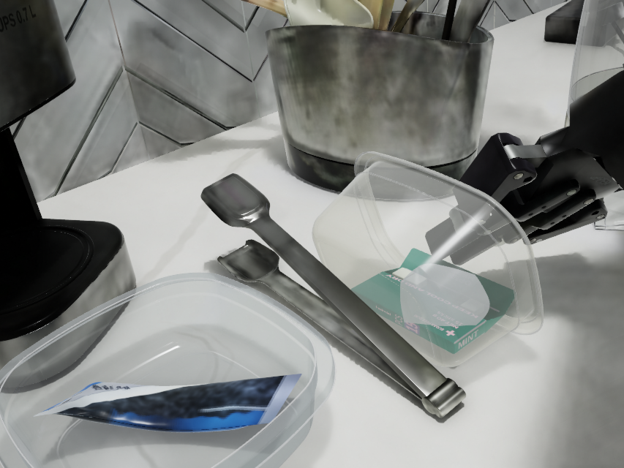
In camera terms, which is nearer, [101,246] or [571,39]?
[101,246]

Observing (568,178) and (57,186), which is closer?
(568,178)

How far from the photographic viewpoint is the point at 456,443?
0.366 meters

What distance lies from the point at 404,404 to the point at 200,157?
42.1cm

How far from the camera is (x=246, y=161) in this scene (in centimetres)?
71.0

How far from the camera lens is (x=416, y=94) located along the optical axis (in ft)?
1.763

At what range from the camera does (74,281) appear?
0.459m

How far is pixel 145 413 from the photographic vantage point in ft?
1.274

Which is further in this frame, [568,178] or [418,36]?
[418,36]

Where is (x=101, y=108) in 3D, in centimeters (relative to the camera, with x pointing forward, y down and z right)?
(68.4, -12.8, -21.4)

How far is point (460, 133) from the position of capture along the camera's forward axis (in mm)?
564

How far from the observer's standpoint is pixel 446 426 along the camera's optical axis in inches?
14.85

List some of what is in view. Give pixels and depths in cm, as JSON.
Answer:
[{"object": "snack bar", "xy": [251, 403], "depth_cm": 38.1}, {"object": "clear container", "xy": [447, 235], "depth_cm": 36.7}, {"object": "silver utensil", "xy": [381, 341], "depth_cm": 40.7}]

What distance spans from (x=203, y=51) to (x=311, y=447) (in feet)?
1.622

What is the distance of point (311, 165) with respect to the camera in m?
0.631

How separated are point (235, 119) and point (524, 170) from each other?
48.4 centimetres

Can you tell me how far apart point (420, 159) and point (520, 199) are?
0.166m

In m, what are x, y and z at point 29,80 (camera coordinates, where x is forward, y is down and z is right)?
(0.392, -0.089, -0.164)
